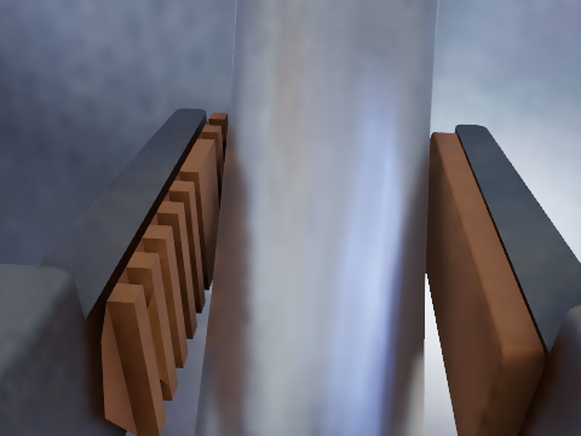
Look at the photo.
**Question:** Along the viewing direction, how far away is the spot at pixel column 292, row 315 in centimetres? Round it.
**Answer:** 5

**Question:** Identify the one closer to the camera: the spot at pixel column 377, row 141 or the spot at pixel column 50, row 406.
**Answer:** spot at pixel column 50, row 406

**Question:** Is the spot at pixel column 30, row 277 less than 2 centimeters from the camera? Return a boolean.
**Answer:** False

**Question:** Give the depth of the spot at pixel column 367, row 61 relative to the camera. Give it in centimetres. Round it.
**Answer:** 7

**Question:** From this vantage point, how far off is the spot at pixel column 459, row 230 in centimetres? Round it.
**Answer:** 5

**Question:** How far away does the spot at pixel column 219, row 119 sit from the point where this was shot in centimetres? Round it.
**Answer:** 7

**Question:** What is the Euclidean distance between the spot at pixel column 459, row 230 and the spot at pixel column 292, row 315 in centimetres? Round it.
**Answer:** 2

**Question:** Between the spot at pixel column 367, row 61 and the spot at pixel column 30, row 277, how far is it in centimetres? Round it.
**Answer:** 5

